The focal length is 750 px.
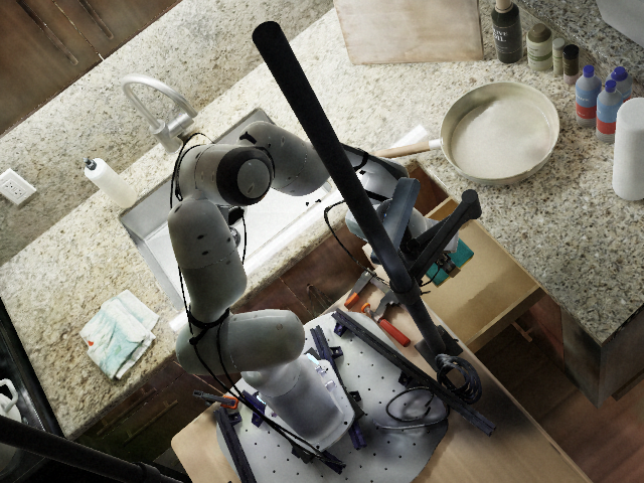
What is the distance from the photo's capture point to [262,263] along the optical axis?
6.344 ft

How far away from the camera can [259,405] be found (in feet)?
5.722

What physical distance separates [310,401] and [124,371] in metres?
0.557

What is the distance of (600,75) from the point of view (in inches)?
72.96

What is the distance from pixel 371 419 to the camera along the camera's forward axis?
5.484 feet

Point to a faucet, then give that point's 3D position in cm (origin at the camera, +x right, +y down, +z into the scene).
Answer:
(148, 79), at (-42.7, -39.7, 184.8)

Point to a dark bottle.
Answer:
(510, 35)

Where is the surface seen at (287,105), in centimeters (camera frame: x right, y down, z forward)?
(-9.9, -38.9, 214.5)

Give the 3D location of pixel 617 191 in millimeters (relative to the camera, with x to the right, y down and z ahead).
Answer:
(671, -113, 1707)

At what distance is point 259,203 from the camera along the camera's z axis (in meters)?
2.224

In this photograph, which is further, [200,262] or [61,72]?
[61,72]

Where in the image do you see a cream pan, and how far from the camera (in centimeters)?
(526, 136), 186.0 centimeters

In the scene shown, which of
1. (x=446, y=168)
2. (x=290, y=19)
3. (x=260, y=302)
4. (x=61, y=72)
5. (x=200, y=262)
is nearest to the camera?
(x=200, y=262)

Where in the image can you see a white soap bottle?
(112,189)

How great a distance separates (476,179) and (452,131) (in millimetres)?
184

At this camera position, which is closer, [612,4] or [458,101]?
[612,4]

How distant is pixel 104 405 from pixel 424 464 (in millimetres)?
821

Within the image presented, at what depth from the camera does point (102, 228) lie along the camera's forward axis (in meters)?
2.147

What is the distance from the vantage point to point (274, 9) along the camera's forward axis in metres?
2.137

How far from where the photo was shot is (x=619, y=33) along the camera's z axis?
5.828 feet

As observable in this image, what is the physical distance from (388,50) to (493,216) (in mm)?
579
